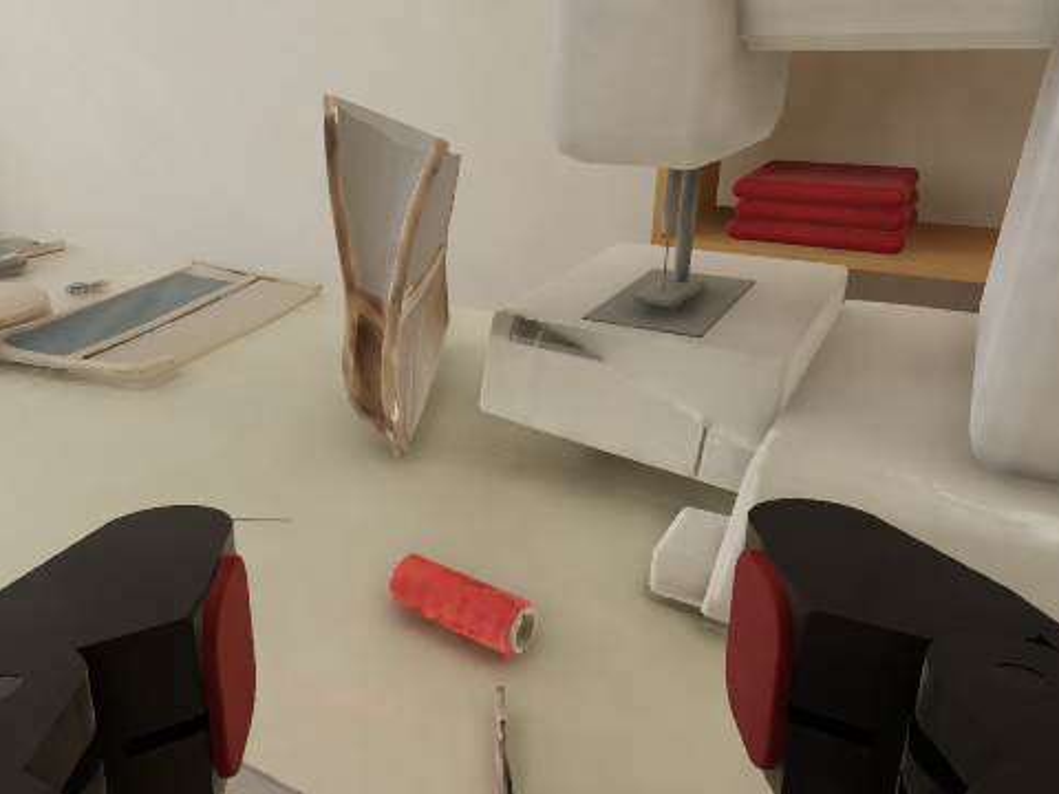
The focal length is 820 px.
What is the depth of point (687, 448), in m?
0.32
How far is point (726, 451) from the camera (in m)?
0.31
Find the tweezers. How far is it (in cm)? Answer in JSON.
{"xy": [504, 759], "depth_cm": 21.4}
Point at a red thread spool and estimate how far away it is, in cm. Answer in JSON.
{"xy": [512, 625], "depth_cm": 25.3}
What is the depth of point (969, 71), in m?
1.58
